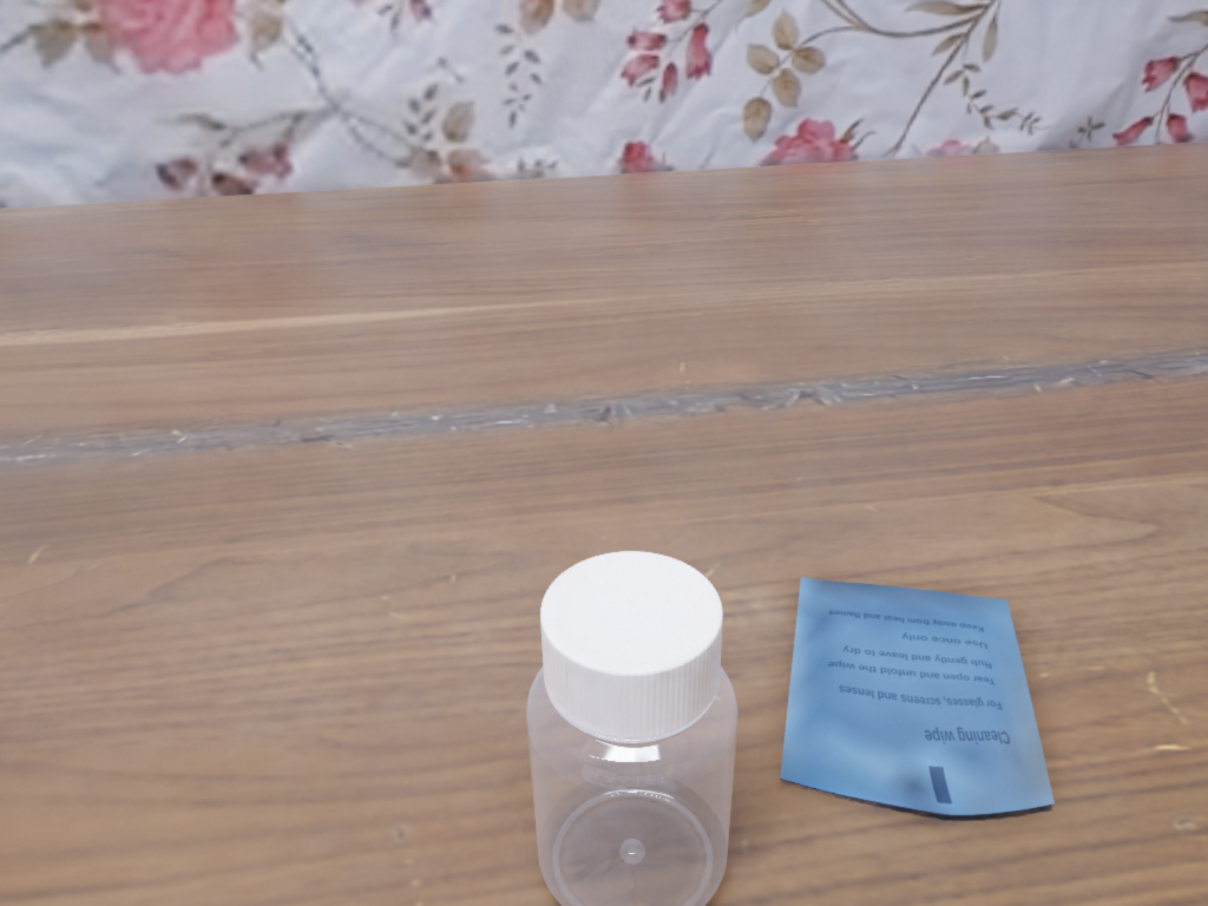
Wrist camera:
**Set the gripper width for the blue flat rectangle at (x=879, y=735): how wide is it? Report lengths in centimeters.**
Close to 6.5 cm.

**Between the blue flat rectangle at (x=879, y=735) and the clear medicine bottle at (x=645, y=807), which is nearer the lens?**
Going with the clear medicine bottle.

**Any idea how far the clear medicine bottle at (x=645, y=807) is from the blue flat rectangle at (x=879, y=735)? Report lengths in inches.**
Just about 3.8 in.

